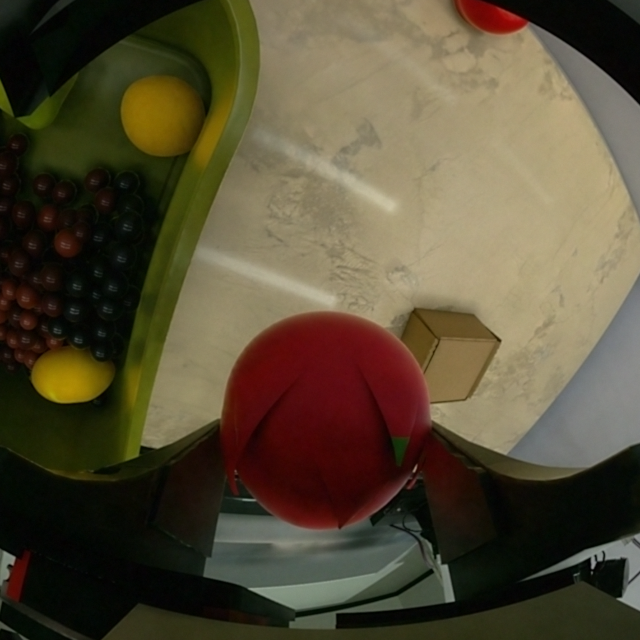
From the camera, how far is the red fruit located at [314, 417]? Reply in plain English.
Somewhere near 0.102 m.

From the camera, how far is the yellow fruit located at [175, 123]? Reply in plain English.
Somewhere near 0.188 m.

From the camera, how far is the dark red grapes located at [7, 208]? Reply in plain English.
Somewhere near 0.193 m.

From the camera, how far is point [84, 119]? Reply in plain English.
Somewhere near 0.210 m.

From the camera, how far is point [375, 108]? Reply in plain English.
Somewhere near 0.285 m.

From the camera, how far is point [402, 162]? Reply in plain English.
Somewhere near 0.321 m.

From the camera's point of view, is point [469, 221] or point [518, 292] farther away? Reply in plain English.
Point [518, 292].

